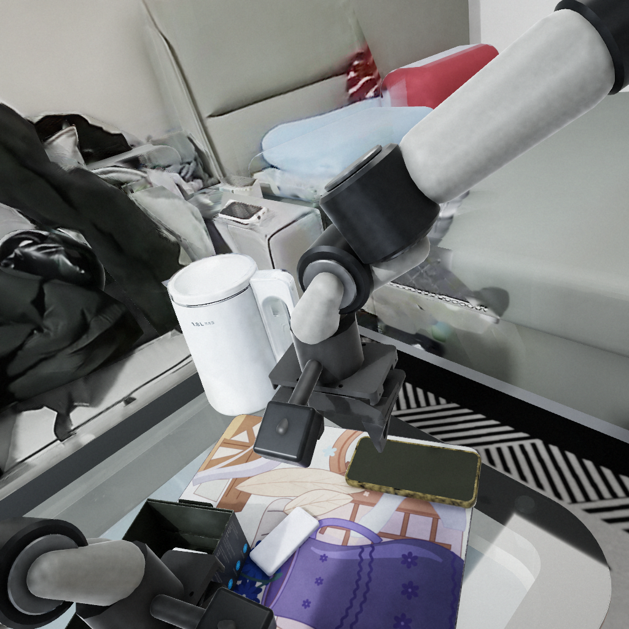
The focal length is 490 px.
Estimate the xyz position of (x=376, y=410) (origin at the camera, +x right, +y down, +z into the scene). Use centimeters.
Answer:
(5.0, 7.8, 40.3)

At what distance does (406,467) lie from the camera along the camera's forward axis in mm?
623

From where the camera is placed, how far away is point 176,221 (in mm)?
1196

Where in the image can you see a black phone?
[425, 472]

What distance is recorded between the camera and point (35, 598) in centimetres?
27.9

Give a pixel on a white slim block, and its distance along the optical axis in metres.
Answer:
(291, 540), 0.573 metres

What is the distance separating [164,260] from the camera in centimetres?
108.1

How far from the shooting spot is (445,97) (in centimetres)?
200.9

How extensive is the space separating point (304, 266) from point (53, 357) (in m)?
0.892

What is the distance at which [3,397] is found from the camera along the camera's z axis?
40.46 inches

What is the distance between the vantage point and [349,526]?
582 mm

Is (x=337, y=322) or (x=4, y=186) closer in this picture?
(x=337, y=322)

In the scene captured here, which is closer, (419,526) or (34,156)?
(419,526)

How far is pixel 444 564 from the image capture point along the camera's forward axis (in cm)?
52.2

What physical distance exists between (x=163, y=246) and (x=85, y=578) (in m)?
0.890

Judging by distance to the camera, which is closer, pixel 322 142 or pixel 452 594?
pixel 452 594

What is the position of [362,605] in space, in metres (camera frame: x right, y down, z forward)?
(0.049, 0.297, 0.503)

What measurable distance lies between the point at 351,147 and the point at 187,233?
68.8cm

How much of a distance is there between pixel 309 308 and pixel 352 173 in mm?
103
